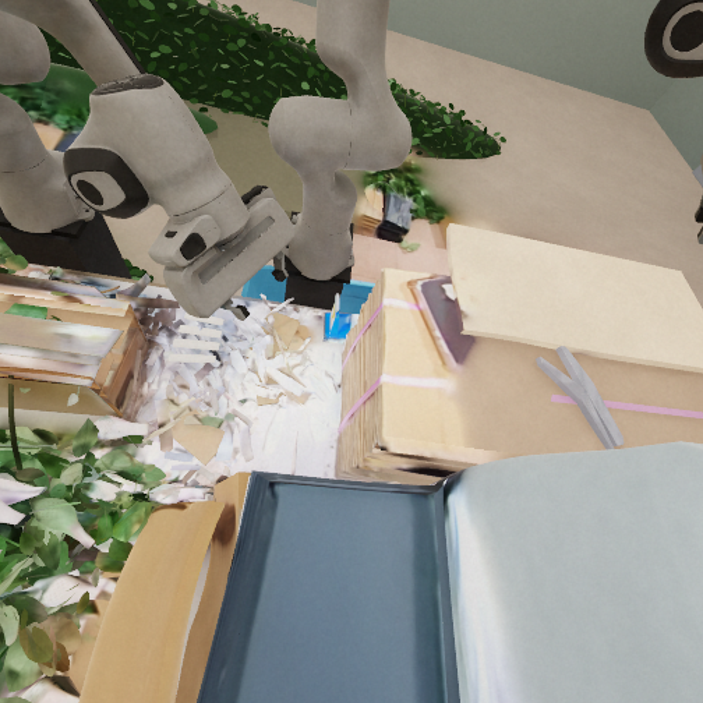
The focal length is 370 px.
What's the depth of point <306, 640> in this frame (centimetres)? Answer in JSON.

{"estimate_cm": 33.3}

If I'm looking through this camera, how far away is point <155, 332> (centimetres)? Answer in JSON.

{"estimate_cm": 72.2}

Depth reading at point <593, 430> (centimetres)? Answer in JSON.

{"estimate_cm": 52.9}

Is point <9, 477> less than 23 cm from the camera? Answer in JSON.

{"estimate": false}

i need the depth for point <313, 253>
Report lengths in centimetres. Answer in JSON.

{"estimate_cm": 82.2}

